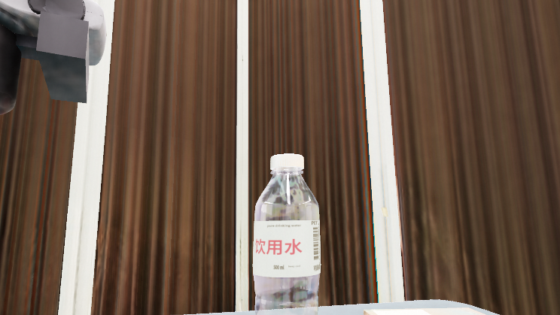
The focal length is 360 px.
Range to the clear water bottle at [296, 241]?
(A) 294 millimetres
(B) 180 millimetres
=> (A) 294 millimetres
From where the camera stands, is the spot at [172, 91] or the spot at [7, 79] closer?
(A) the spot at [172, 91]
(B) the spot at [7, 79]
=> (B) the spot at [7, 79]
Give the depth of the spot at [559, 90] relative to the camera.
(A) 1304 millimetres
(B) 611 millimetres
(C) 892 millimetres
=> (C) 892 millimetres
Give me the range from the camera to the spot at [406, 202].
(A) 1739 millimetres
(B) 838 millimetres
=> (B) 838 millimetres
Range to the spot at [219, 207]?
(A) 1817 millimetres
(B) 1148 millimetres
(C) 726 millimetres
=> (B) 1148 millimetres
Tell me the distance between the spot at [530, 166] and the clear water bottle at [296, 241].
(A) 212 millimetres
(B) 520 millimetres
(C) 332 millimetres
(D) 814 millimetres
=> (D) 814 millimetres
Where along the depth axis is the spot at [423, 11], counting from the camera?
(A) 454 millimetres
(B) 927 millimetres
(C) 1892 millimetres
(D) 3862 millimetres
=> (B) 927 millimetres
